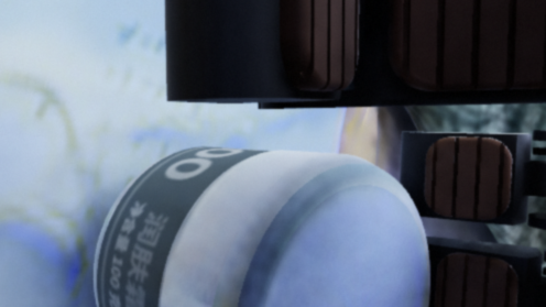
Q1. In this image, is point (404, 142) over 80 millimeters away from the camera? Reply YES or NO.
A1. YES.

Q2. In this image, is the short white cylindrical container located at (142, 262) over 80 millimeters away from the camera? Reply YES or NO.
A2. YES.

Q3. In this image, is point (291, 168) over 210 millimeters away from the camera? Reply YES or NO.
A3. NO.

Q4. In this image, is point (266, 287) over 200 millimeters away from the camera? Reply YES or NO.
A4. NO.

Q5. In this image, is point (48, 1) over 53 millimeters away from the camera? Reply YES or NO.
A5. YES.

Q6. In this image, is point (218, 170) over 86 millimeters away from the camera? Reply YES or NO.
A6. YES.

